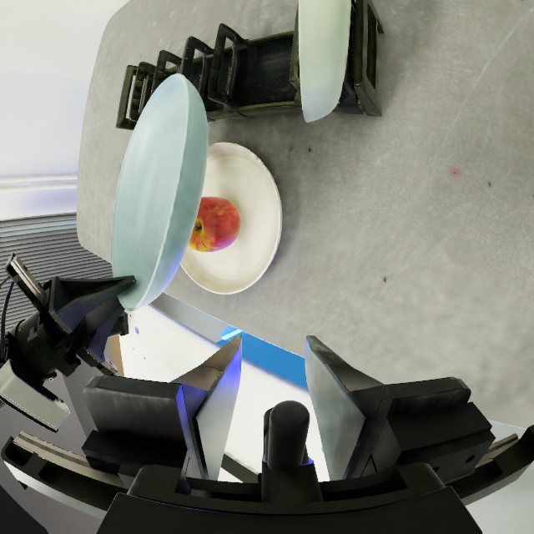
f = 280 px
Input: With respect to the gripper, is the spot at pixel <243, 229> located on the left or on the right? Answer in a sentence.
Output: The spot at pixel <243, 229> lies to the gripper's left.
Input: To center the green plate located at <322, 98> on the gripper's axis, what sideways and vertical motion is required (centimeters)? Answer in a sentence.
Output: The in-plane displacement between the gripper axis and the green plate located at <322, 98> amounts to 3.4 centimetres to the right and 13.9 centimetres up.
Input: Relative to the fingertips, is the spot at pixel <134, 135> or the blue plate located at <176, 129> nearer? Answer in a sentence.
Output: Between the spot at pixel <134, 135> and the blue plate located at <176, 129>, the closer to the fingers is the blue plate located at <176, 129>.
